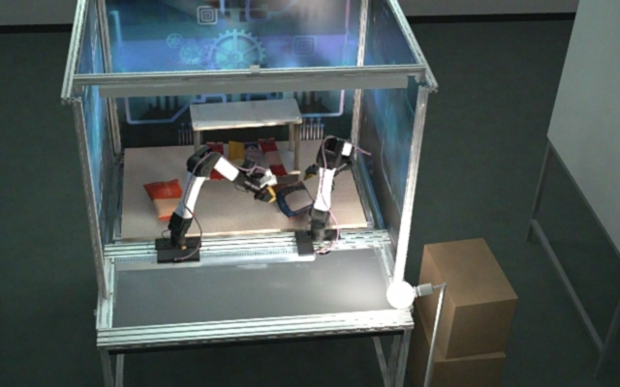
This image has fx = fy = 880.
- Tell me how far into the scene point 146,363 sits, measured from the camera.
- It's 431 centimetres away.
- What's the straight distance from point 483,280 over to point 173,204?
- 142 centimetres or so.
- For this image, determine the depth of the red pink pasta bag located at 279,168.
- That's 419 centimetres.
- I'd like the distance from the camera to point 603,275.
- Roughly 495 centimetres.
